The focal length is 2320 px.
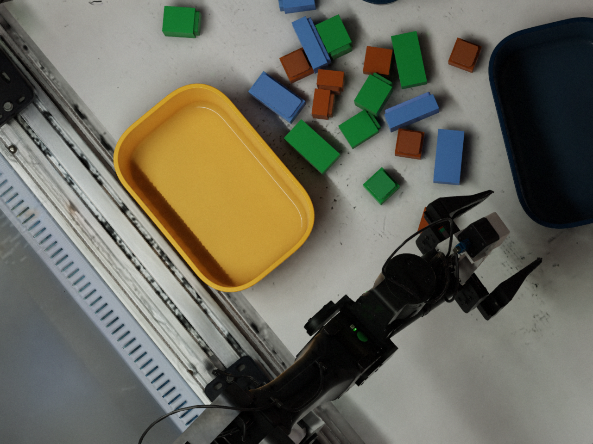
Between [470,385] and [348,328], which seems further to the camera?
[470,385]

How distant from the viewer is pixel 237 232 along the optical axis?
282.1 centimetres

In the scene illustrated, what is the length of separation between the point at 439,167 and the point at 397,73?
0.133 meters

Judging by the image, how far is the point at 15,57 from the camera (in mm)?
2869

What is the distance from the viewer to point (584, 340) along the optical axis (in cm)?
278.1

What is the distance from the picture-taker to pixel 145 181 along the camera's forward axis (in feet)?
9.304

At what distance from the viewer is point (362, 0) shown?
112.19 inches

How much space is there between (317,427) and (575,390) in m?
0.341

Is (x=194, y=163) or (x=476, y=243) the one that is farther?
(x=194, y=163)

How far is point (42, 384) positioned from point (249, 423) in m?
0.498

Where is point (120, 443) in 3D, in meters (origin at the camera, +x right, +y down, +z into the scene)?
(-0.213, 0.268, 2.804)

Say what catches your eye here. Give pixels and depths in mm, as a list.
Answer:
- yellow container (196, 140): 2838 mm
- orange-brown toy brick (325, 101): 2805 mm
- brown toy brick (377, 62): 2814 mm
- green notched toy brick (179, 21): 2828 mm
- long green toy brick (306, 136): 2809 mm

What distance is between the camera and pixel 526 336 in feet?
9.142

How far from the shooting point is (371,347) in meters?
2.564

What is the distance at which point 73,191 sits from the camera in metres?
2.841

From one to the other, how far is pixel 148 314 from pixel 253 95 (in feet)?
0.971

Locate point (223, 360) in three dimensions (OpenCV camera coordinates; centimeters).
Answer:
(-8.8, 16.8, 280.4)
